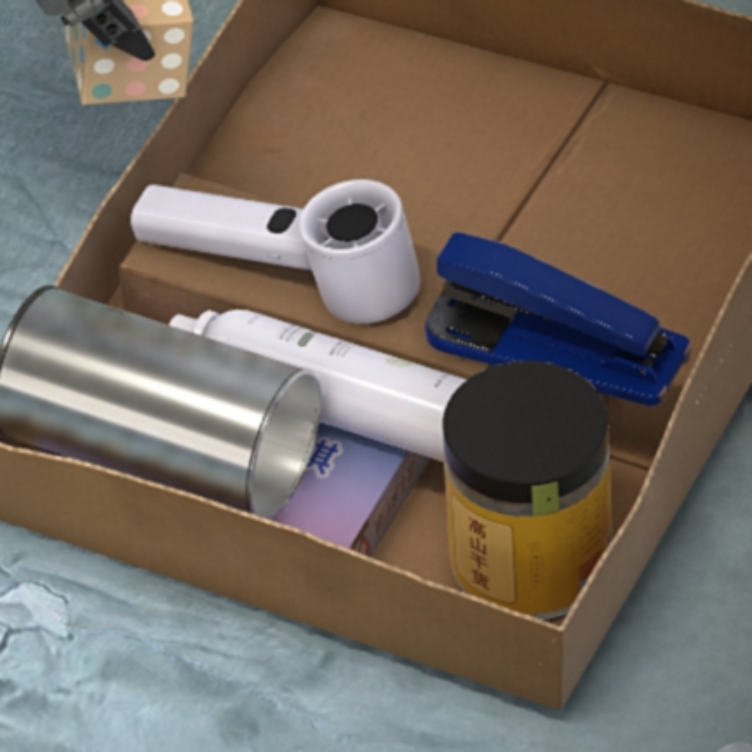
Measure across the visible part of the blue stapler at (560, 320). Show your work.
Physical size ≈ 13.3 cm
Edge pixels: (444, 290), (690, 355)
Apparent size = √((690 − 444)² + (355 − 290)²) = 254 px
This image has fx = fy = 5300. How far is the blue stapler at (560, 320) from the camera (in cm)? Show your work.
Distance = focal length × physical size ÷ apparent size = 5300 × 13.3 ÷ 254 = 277.5 cm
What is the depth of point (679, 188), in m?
2.94
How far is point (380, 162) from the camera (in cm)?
297.4
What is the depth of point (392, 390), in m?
2.76
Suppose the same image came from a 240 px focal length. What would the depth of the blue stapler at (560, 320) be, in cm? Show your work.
Distance = focal length × physical size ÷ apparent size = 240 × 13.3 ÷ 254 = 12.6 cm
